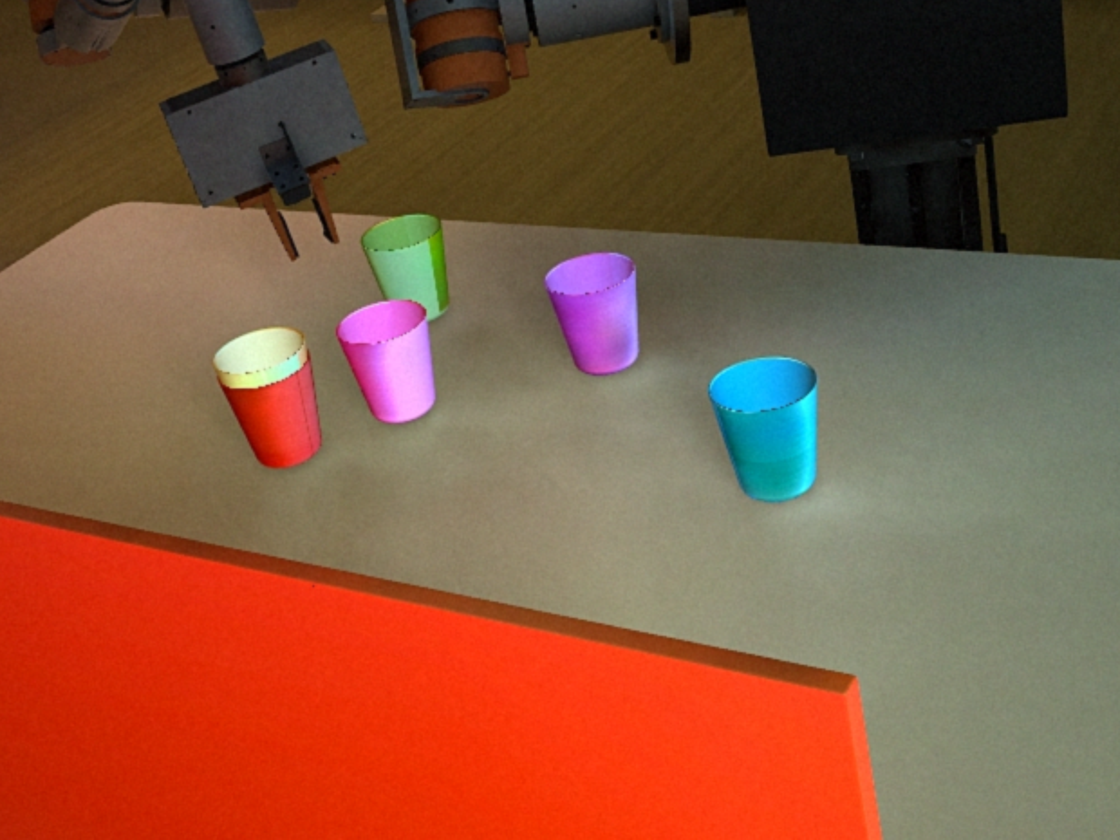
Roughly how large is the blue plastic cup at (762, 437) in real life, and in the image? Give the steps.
True span: about 10.2 cm
Opposite edges: (762, 355), (762, 499)
Span in pixels = 499 - 355 = 144 px
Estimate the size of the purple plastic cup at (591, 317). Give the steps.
True span: about 10.4 cm
Opposite edges: (588, 253), (594, 375)
Span in pixels = sqrt((594 - 588)^2 + (375 - 253)^2) = 122 px
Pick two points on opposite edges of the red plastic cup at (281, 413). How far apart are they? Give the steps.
True span: about 6.3 cm
Opposite edges: (240, 425), (316, 403)
Span in pixels = sqrt((316 - 240)^2 + (425 - 403)^2) = 79 px
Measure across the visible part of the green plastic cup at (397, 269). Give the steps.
True span: about 6.7 cm
Opposite edges: (372, 272), (445, 265)
Span in pixels = sqrt((445 - 372)^2 + (272 - 265)^2) = 73 px
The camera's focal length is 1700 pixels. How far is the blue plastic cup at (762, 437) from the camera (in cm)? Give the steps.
Distance = focal length * true span / span in pixels = 1700 * 10.2 / 144 = 120.4 cm
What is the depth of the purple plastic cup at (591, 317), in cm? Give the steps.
Distance = focal length * true span / span in pixels = 1700 * 10.4 / 122 = 144.9 cm
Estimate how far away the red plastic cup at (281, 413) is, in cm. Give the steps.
Distance = focal length * true span / span in pixels = 1700 * 6.3 / 79 = 135.6 cm
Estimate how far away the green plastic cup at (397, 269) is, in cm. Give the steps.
Distance = focal length * true span / span in pixels = 1700 * 6.7 / 73 = 156.0 cm
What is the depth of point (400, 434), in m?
1.388
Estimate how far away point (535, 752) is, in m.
0.528
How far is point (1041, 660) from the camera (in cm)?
99.9
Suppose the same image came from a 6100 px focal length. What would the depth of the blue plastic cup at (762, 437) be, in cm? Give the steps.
Distance = focal length * true span / span in pixels = 6100 * 10.2 / 144 = 432.1 cm
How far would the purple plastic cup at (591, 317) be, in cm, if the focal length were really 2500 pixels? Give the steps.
Distance = focal length * true span / span in pixels = 2500 * 10.4 / 122 = 213.1 cm
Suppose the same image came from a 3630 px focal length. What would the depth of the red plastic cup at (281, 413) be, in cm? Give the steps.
Distance = focal length * true span / span in pixels = 3630 * 6.3 / 79 = 289.5 cm
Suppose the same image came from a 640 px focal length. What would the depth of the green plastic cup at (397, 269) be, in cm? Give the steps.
Distance = focal length * true span / span in pixels = 640 * 6.7 / 73 = 58.7 cm
